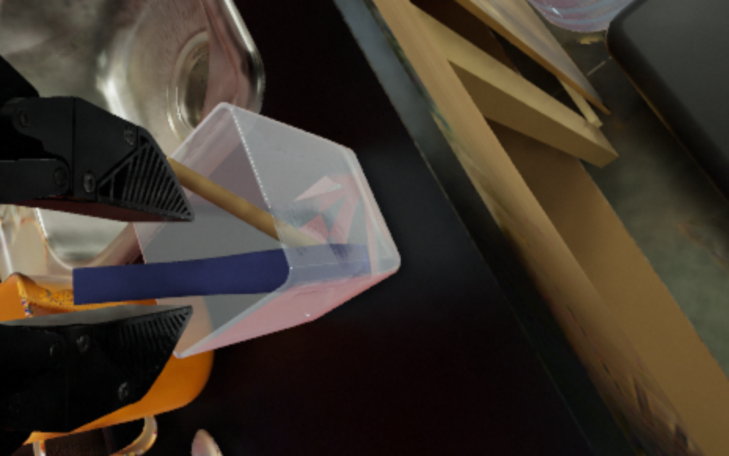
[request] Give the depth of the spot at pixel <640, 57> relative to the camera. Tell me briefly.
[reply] Roughly 827 mm.
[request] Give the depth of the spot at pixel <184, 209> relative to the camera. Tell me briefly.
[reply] Roughly 190 mm.
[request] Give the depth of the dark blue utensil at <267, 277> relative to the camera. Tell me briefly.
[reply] Roughly 232 mm.
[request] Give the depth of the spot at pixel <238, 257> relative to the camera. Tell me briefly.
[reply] Roughly 232 mm.
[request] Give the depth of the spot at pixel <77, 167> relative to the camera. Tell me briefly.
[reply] Roughly 126 mm.
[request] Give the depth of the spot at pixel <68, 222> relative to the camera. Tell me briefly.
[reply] Roughly 489 mm.
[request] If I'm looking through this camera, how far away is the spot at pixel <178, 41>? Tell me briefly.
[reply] I'd estimate 562 mm.
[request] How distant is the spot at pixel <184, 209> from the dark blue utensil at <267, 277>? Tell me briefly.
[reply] I'd say 55 mm.
